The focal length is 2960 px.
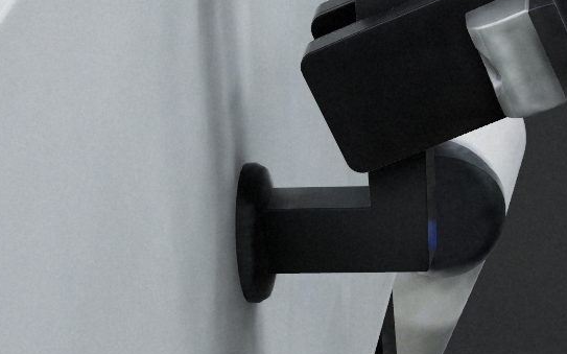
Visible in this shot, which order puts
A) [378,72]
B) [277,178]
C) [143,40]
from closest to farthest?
[143,40] < [378,72] < [277,178]

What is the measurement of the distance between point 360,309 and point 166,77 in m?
0.19

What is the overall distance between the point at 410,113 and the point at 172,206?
0.05 meters

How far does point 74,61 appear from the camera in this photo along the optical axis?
36.8cm

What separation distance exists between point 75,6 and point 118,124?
0.086 ft

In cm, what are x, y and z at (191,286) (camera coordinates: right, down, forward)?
(-1.3, 1.6, 43.5)

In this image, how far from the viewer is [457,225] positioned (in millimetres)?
2168

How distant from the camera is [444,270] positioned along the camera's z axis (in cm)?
218.4

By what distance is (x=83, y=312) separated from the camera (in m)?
0.37

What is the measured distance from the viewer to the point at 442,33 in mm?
452

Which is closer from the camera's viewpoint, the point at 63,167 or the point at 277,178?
the point at 63,167

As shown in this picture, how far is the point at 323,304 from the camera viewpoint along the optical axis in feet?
1.82

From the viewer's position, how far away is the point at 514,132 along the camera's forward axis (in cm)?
226.4

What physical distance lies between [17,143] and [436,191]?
182.2 cm

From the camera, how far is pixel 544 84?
440 millimetres

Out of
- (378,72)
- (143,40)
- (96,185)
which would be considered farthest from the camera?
(378,72)

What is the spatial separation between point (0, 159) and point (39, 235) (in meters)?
0.02

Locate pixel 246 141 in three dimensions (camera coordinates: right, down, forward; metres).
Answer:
(-0.006, -0.006, 0.482)

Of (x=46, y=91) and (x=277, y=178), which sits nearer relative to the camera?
(x=46, y=91)

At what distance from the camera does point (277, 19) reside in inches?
20.18

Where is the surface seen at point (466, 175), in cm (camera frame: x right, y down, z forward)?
(13.3, -0.1, 215.0)

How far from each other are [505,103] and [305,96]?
0.10 metres

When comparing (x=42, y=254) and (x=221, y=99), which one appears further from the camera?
(x=221, y=99)
